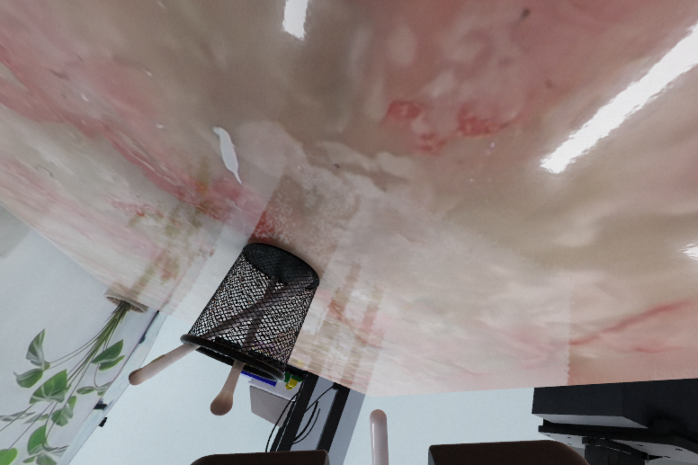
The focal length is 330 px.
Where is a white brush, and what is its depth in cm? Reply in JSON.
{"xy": [378, 459], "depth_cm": 12.1}
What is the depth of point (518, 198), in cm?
15.0
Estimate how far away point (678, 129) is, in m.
0.105
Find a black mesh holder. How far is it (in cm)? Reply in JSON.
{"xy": [279, 265], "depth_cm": 30.8}
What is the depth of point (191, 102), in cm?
16.6
